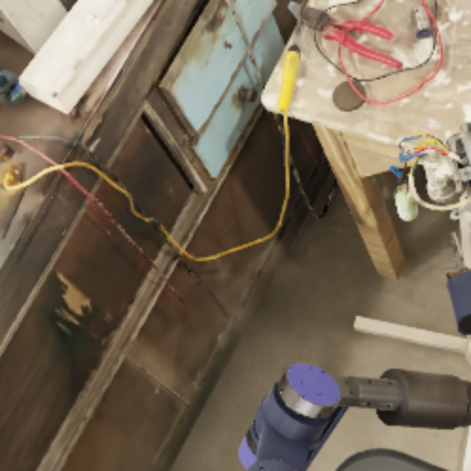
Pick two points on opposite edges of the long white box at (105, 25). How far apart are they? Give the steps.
Real size ≈ 9.4 cm
Edges: (75, 3), (123, 39)
Apparent size = sqrt((123 - 75)^2 + (39 - 3)^2) = 60 px
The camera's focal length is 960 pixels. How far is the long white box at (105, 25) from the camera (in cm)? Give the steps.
Distance from the camera = focal length * real size / apparent size = 960 * 9.4 / 60 = 150.4 cm
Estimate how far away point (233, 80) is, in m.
1.81
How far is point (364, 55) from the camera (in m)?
1.58
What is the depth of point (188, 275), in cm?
196.9
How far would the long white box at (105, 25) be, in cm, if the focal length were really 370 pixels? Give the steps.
Distance from the camera = focal length * real size / apparent size = 370 * 9.4 / 60 = 58.0 cm
